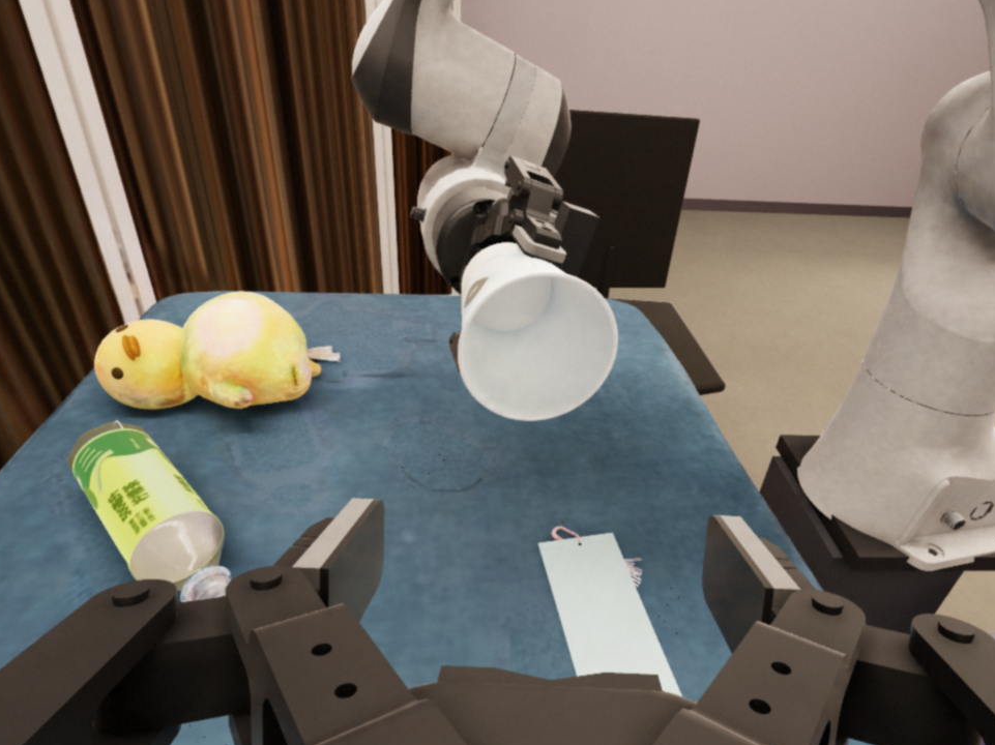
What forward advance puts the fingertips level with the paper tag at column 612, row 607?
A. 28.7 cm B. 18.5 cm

A

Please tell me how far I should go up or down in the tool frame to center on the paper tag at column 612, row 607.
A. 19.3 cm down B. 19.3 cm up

A

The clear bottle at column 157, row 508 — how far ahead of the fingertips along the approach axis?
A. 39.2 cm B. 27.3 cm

B

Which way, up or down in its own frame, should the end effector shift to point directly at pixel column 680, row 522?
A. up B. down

B

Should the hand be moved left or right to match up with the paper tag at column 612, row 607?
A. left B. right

B

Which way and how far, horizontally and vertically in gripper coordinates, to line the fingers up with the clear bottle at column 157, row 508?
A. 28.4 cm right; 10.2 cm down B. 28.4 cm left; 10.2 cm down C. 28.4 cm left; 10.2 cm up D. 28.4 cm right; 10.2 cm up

B

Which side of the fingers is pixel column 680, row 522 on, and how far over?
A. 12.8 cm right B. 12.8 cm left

A

